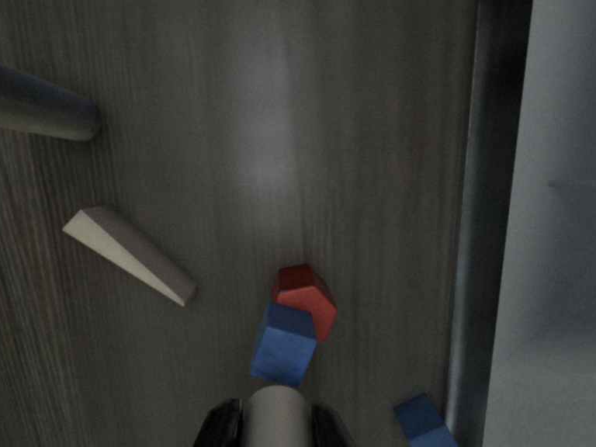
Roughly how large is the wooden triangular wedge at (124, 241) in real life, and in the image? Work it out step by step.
True span ~ 9.2 cm
Opposite edges: (77, 212), (196, 287)
Span in the image = sqrt((196 - 77)**2 + (287 - 212)**2) = 141 px
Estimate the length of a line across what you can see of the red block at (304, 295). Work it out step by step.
True span ~ 5.0 cm
Opposite edges: (277, 272), (333, 320)
Span in the image = sqrt((333 - 277)**2 + (320 - 272)**2) = 74 px
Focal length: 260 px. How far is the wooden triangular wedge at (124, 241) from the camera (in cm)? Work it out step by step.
Depth = focal length * true span / span in the image = 260 * 9.2 / 141 = 17.0 cm
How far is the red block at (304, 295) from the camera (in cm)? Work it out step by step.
Depth = focal length * true span / span in the image = 260 * 5.0 / 74 = 17.6 cm
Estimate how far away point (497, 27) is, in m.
0.16
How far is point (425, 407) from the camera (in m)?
0.21
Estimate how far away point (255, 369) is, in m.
0.14
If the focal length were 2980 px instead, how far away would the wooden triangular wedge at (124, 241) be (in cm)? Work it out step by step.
Depth = focal length * true span / span in the image = 2980 * 9.2 / 141 = 194.4 cm
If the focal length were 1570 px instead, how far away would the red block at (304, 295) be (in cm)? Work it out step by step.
Depth = focal length * true span / span in the image = 1570 * 5.0 / 74 = 106.1 cm
